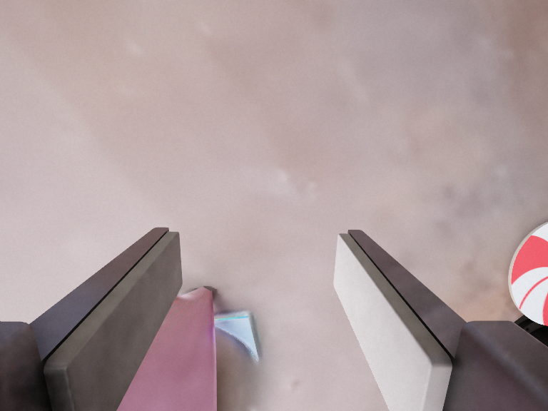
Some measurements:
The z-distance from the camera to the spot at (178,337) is 21.2 centimeters.
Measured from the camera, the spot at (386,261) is 6.4 centimeters away.
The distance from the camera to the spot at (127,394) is 19.6 centimeters.
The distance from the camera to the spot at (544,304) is 24.8 centimeters.
